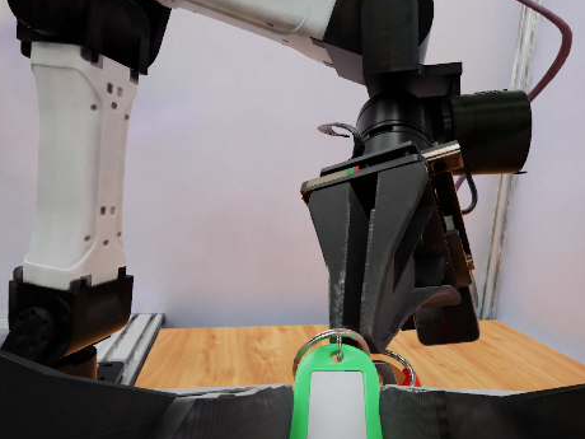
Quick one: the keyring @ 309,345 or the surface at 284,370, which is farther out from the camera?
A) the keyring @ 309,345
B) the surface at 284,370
B
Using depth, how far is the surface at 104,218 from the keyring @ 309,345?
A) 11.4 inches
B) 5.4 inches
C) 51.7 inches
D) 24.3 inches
A
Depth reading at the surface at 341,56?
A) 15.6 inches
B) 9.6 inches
B
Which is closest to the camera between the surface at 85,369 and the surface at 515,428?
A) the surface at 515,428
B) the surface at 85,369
A
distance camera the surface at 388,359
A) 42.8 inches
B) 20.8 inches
B
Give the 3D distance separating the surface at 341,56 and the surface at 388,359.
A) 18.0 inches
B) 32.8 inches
A
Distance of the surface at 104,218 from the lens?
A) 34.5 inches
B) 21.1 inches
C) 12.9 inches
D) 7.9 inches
C
